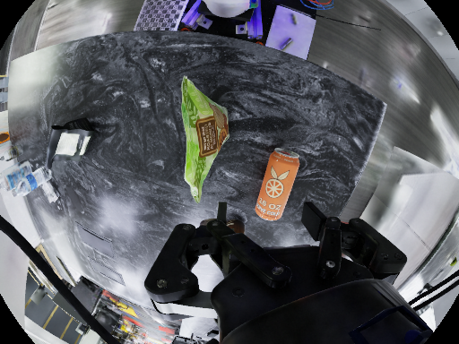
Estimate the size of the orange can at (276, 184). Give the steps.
Actual size ≈ 15.9 cm
Opposite edges: (265, 219), (288, 150)
Size in the image = √((288 - 265)² + (219 - 150)²) = 73 px
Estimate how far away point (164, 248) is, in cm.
8.6
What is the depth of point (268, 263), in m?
0.072
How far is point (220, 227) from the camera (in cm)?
11.1
